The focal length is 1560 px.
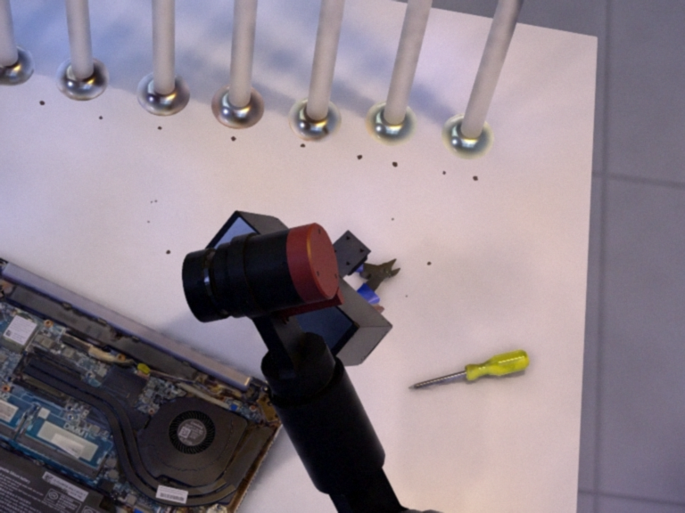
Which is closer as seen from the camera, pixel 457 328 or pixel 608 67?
pixel 457 328

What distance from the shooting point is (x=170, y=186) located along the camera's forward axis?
1.486m

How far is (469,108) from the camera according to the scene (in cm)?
149.0

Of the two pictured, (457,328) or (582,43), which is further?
(582,43)

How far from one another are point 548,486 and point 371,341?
238 millimetres

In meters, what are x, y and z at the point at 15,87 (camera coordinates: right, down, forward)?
(-0.318, -0.164, 1.522)

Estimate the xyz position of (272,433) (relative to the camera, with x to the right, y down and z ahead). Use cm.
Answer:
(-6.1, 15.5, 137.0)

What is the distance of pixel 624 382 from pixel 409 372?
124.1cm

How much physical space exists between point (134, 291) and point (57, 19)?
31.6 centimetres

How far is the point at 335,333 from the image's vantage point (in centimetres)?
120.9

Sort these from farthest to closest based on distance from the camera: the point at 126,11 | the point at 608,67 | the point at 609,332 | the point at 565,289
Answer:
the point at 608,67 > the point at 609,332 > the point at 126,11 > the point at 565,289

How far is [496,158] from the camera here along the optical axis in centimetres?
153.7

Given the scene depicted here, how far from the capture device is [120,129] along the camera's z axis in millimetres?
1511

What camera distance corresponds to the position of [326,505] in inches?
53.22

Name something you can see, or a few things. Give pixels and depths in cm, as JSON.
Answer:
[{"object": "blue handled pliers", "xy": [379, 273], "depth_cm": 145.5}, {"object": "yellow handled screwdriver", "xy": [516, 360], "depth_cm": 141.3}, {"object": "metal bars", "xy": [459, 135], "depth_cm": 152.8}]

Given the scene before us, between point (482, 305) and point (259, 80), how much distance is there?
1.052 feet

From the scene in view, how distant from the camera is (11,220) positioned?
4.767 ft

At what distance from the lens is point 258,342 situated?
1418mm
